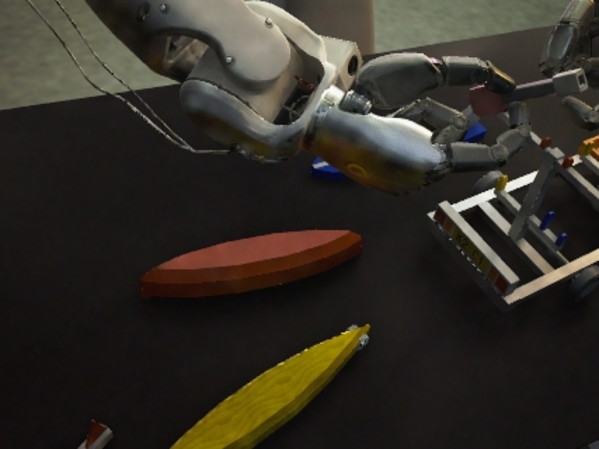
- Tell me how far into the scene the kayak at x=272, y=409 sits, measured from the camera.
(a) 2.171 m
(b) 1.159 m
(c) 0.618 m
(d) 0.330 m
- (c)
- Distance, the trailer at x=525, y=220 to the surface at x=149, y=336?
(a) 0.955 m
(b) 0.392 m
(c) 0.611 m
(d) 1.490 m
- (b)
- Is the toy at x=94, y=434 at a shallower depth than the trailer at x=525, y=220?
(a) No
(b) Yes
- (b)
- In this photo, does the surface at x=209, y=218 lie less than 2 m from the point the shot was taken from?
(a) Yes
(b) No
- (a)
- Check whether the surface at x=456, y=61 lies at a greater depth than the surface at x=129, y=230.
(a) Yes
(b) No
- (b)
